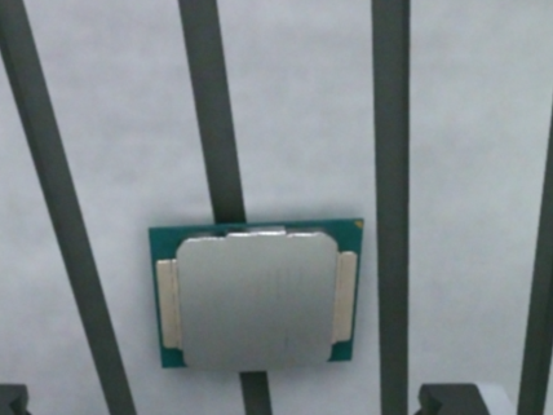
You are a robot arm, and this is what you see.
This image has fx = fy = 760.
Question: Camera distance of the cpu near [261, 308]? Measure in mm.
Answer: 197 mm

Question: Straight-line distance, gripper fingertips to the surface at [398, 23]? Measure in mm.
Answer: 93 mm

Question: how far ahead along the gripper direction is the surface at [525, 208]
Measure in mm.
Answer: 51 mm

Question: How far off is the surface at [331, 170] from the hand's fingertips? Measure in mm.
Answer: 64 mm

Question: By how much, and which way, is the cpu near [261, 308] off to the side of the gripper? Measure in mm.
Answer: 12 mm to the right

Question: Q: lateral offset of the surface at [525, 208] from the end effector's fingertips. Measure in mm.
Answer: 76 mm to the right

